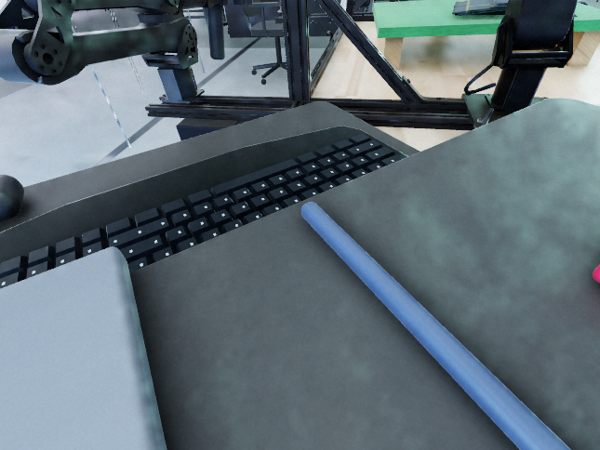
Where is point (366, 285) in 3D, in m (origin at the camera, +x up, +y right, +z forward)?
(-0.023, 0.025, 0.114)

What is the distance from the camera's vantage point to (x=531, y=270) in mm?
115

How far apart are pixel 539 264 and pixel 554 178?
0.067m

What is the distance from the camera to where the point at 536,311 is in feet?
0.336

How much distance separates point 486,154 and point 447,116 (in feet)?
1.282

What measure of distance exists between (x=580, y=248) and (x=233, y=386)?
141 mm

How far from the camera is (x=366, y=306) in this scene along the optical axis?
0.354 feet

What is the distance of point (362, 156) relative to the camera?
33.0 centimetres

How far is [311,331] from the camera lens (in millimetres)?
102

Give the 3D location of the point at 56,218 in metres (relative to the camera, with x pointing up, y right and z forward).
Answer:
(0.005, -0.226, 0.283)

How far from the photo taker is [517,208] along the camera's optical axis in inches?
5.52

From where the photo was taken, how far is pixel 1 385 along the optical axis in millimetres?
84

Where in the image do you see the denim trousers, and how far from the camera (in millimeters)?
(468, 6), 726 millimeters

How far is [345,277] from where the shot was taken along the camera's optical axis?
0.118m

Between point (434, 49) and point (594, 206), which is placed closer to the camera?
point (594, 206)

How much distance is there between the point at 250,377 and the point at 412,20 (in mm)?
858

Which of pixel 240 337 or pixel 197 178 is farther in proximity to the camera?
pixel 197 178

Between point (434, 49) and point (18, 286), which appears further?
point (434, 49)
